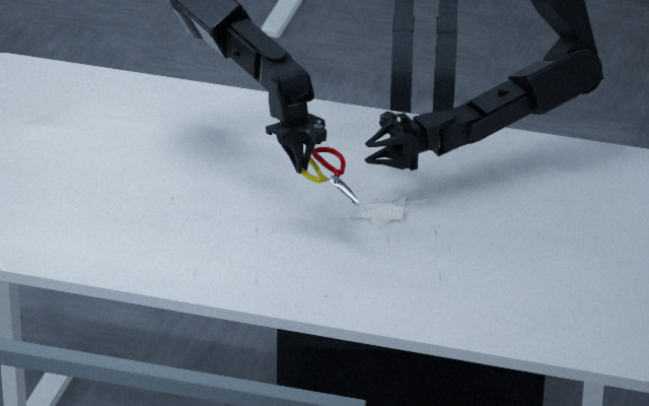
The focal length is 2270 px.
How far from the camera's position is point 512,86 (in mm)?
4619

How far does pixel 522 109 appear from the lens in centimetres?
460.4

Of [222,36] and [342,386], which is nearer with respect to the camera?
[222,36]

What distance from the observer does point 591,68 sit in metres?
4.624

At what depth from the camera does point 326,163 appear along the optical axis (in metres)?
4.455

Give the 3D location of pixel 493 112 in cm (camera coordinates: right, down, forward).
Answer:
(34.0, -18.3, 457.2)

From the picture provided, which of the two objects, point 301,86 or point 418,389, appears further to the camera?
point 418,389

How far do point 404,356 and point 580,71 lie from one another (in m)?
0.810

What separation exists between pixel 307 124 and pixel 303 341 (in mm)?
799

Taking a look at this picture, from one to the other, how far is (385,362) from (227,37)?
0.942m

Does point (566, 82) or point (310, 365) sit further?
point (310, 365)

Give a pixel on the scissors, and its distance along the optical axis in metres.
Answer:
(334,181), 4.406 metres

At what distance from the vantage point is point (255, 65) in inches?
174.15

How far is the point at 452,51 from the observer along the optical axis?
4.904 m

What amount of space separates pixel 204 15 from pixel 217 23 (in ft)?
0.131

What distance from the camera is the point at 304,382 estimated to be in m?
5.077

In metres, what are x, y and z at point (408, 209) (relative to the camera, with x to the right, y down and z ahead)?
(0.167, 0.013, 4.532)

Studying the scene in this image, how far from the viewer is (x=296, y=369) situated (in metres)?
5.077
